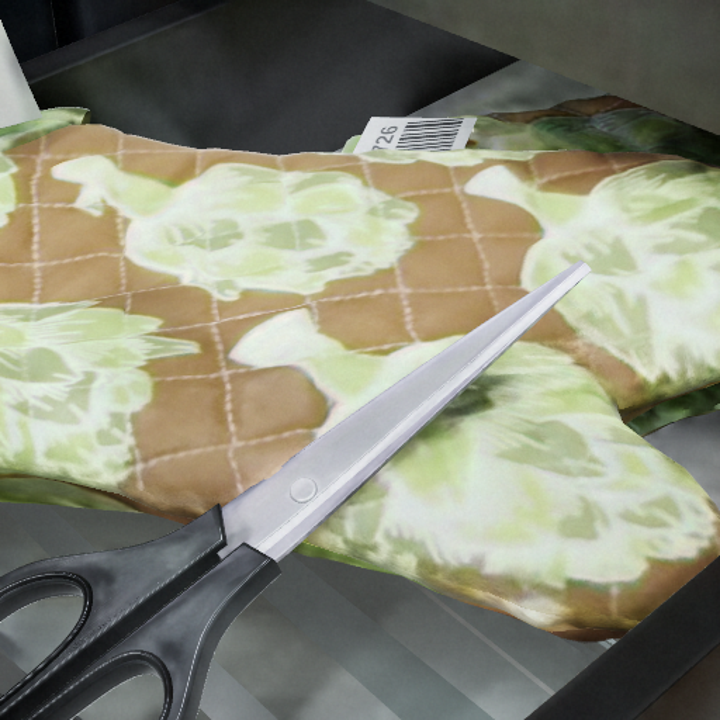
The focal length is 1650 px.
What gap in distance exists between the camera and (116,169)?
0.441m

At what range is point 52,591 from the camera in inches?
13.21

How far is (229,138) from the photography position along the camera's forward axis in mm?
527

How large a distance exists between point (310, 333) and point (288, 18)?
0.186m

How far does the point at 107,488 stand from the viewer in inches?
13.79

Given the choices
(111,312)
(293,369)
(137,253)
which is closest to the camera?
(293,369)

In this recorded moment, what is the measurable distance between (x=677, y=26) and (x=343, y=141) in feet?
0.697

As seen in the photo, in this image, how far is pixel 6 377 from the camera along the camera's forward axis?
0.359 m

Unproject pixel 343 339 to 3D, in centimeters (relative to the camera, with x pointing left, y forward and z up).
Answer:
(0.4, 36.7, 0.5)

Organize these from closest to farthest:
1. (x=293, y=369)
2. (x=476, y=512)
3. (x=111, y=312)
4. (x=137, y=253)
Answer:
(x=476, y=512)
(x=293, y=369)
(x=111, y=312)
(x=137, y=253)

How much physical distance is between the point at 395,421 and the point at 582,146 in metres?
0.200

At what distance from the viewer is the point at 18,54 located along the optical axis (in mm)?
532

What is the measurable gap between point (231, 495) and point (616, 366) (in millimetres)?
92

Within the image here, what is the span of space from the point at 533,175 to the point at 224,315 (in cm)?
9.5

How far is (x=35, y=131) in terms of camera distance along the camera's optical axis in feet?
1.483

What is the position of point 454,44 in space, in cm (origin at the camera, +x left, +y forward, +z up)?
(-3.4, 58.9, 11.3)

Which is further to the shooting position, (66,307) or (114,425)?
(66,307)

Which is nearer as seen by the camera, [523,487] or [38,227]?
[523,487]

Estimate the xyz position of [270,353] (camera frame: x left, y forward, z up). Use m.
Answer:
(0.020, 0.365, 0.001)

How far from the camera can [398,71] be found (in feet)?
1.880

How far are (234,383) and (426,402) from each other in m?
0.045

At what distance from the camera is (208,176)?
1.440 feet

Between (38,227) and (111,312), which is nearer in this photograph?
(111,312)
